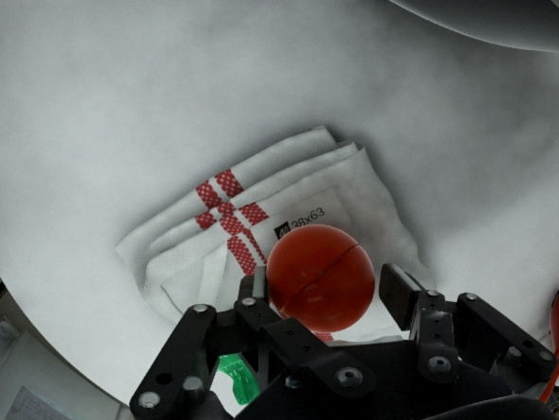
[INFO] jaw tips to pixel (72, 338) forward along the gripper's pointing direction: 2.5 inches
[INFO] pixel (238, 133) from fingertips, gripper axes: 1.9 inches left; 3.1 inches up; 0.5 inches forward
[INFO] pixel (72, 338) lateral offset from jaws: 9.3 inches left
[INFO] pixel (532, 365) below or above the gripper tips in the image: below
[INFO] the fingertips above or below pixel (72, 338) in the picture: above
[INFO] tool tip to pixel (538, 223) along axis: 0.9 inches
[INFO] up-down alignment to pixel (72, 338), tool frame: 4.4 inches down
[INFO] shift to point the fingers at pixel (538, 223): 7.8 inches right; 1.1 inches up
